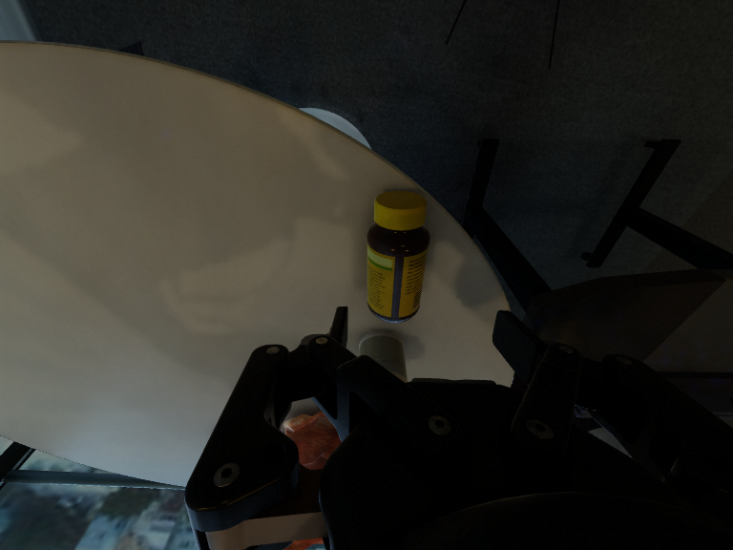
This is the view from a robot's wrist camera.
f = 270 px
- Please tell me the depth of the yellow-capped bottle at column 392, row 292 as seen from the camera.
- 9 inches
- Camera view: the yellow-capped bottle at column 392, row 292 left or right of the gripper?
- left
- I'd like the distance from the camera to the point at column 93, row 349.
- 14 inches
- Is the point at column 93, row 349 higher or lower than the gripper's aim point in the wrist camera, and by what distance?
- 5 inches down
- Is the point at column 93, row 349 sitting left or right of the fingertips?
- left
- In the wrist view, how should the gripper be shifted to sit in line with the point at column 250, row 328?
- 7 inches left, 3 inches down
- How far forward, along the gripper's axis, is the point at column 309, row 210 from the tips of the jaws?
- 3 inches
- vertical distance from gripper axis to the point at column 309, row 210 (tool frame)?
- 2 inches up
